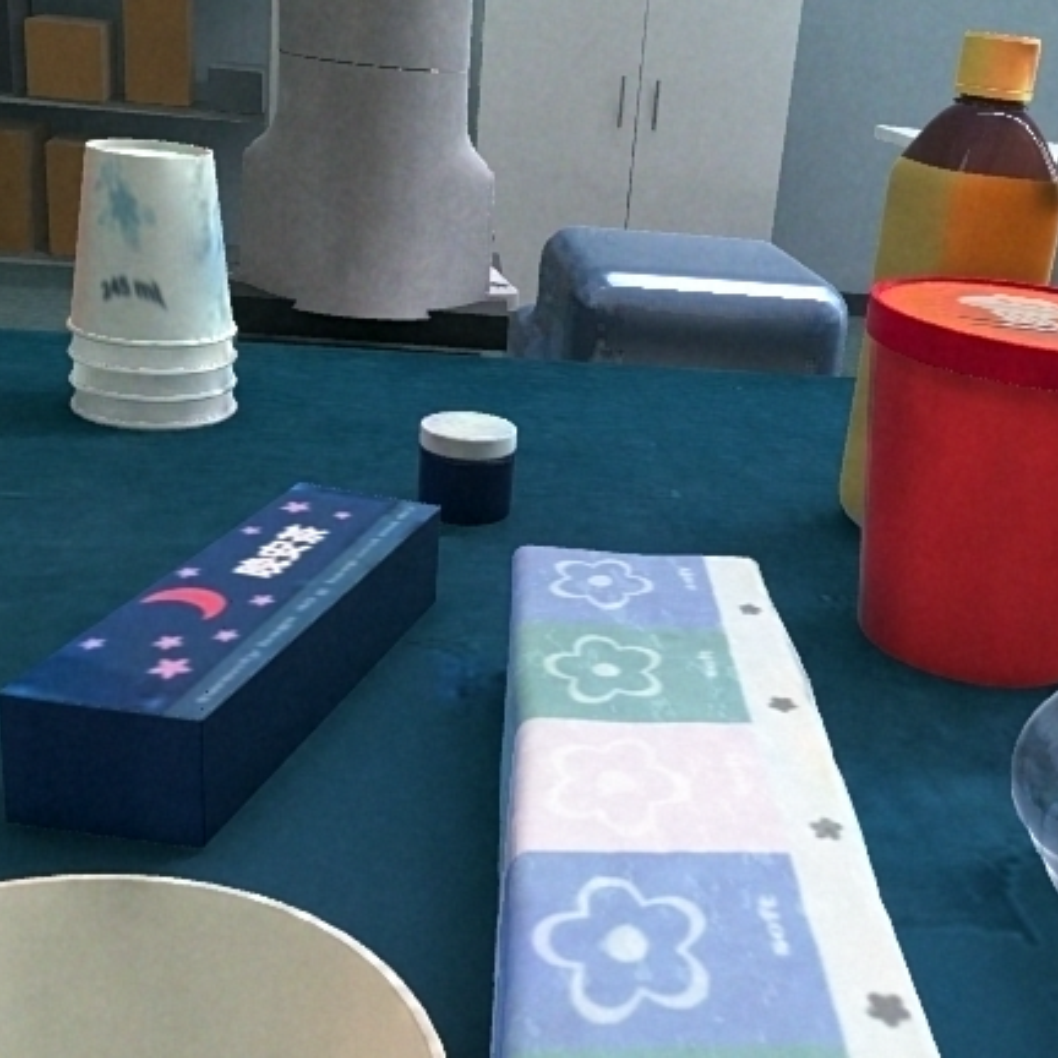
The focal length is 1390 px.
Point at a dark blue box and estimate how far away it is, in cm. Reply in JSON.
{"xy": [199, 664], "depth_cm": 35.4}
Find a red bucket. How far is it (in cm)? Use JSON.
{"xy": [1024, 517], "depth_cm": 45.1}
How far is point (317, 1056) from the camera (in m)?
0.23
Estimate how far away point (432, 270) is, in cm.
82.5
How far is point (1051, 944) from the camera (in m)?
0.35
